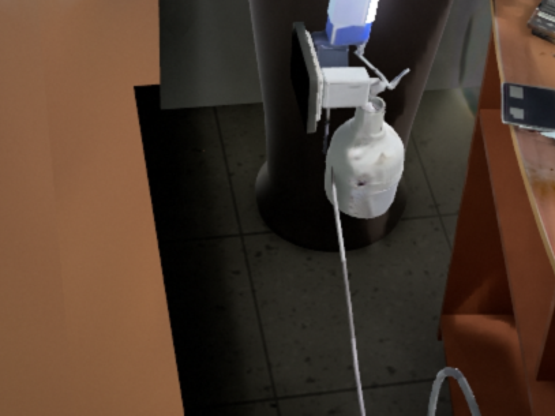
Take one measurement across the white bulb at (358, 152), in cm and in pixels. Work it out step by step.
True size ≈ 7.2 cm
Opposite edges: (330, 143), (403, 167)
Size in the image = √((403 − 330)² + (167 − 143)²) = 77 px
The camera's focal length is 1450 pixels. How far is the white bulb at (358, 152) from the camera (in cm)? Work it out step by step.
Depth = focal length × true size ÷ size in the image = 1450 × 7.2 ÷ 77 = 135.6 cm
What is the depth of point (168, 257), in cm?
229.0
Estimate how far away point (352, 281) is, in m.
2.287
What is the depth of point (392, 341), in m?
2.206
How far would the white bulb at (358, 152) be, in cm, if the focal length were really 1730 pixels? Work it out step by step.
Depth = focal length × true size ÷ size in the image = 1730 × 7.2 ÷ 77 = 161.8 cm
